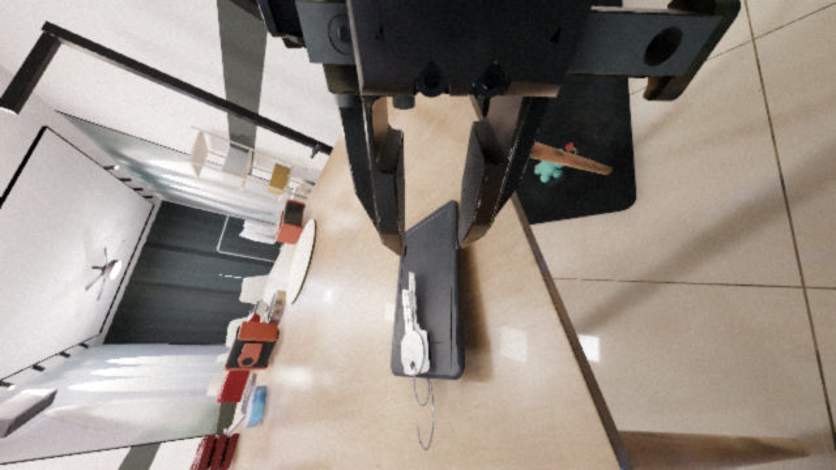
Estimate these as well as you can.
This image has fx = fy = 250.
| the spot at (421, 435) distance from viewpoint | 5.9 inches |
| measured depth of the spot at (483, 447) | 4.6 inches |
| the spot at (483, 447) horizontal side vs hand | right |
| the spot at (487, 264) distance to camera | 5.6 inches |
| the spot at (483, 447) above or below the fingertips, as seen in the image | below |
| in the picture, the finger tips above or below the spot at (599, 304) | above |
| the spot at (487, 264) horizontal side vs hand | right |
